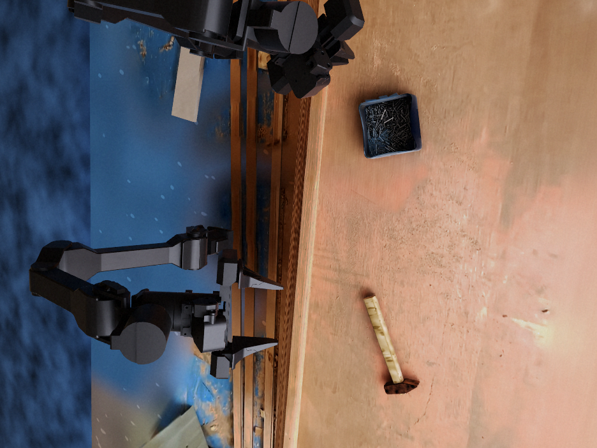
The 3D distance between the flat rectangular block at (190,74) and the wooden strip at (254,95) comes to 0.28 m.
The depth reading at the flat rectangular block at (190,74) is 1.47 m.
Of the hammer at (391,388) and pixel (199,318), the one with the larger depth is the hammer at (391,388).
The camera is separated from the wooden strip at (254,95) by 1.35 m.
